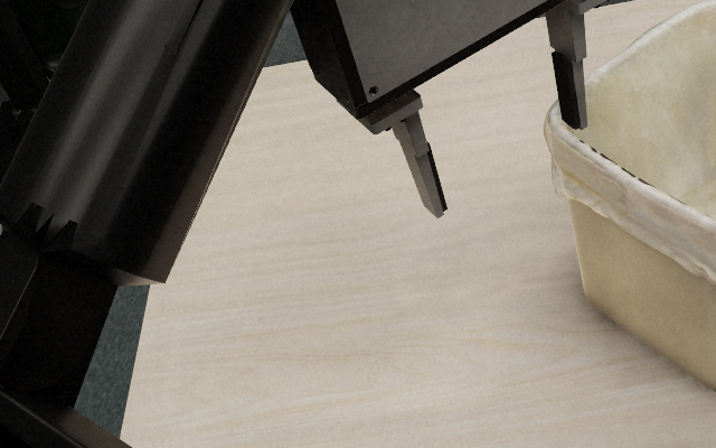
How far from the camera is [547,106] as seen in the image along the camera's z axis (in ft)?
2.720

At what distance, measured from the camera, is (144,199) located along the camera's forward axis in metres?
0.287

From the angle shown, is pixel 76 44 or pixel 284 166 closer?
pixel 76 44

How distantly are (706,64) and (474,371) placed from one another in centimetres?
24.0

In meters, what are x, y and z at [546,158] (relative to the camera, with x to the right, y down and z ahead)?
(0.141, -0.049, 0.788)

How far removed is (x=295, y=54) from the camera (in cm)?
197.2

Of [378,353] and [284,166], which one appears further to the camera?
[284,166]

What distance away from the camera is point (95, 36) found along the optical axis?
0.287 metres

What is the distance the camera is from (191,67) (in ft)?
0.939

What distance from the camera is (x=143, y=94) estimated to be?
28.3 centimetres

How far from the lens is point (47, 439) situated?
0.906 feet

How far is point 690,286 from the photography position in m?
0.563

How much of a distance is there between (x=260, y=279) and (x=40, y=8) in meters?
1.416

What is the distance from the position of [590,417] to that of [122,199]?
0.413 m

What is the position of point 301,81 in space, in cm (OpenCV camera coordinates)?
(-5.0, -12.6, 92.7)

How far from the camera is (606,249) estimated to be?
616 mm

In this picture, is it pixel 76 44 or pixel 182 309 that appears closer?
pixel 76 44

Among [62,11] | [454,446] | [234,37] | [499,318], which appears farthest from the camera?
[62,11]

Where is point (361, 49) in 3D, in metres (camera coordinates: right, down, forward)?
(0.002, -0.072, 0.434)

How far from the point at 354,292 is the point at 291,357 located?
0.216ft

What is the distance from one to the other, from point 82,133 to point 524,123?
579mm

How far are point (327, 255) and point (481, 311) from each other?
0.130 m

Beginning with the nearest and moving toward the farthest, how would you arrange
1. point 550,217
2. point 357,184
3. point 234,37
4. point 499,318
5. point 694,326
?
point 234,37, point 694,326, point 499,318, point 550,217, point 357,184
